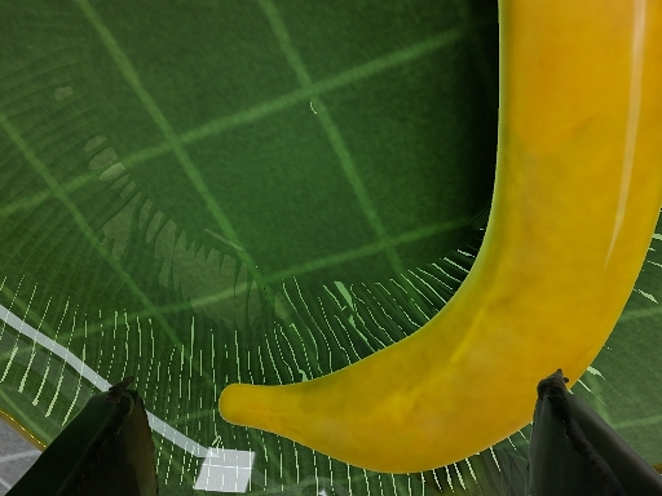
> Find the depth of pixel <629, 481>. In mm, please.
75 mm
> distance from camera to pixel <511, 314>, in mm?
145 mm
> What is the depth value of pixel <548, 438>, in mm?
89 mm
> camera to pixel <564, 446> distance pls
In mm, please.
84 mm
